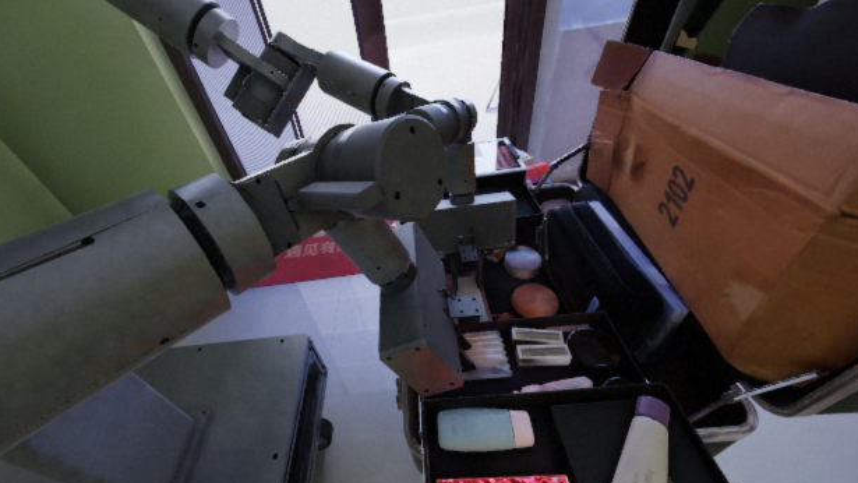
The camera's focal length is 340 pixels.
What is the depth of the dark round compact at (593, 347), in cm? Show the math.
Actual size ≈ 6.2 cm
Opposite edges: (593, 328), (593, 375)
Size in the image = 375 − 328 = 47 px
Distance = focal length × actual size ÷ size in the image = 340 × 6.2 ÷ 47 = 44.9 cm
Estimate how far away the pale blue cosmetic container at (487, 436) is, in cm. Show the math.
Actual size ≈ 7.5 cm
Opposite edges: (438, 429), (511, 429)
Size in the image = 511 − 438 = 73 px
Distance = focal length × actual size ÷ size in the image = 340 × 7.5 ÷ 73 = 34.9 cm
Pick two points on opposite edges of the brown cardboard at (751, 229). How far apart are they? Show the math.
Actual size ≈ 28.2 cm
Opposite edges: (720, 353), (788, 86)
Size in the image = √((788 − 720)² + (353 − 86)²) = 276 px
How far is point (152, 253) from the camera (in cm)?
13.3
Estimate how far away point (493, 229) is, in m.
0.562
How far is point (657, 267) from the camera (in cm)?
53.4
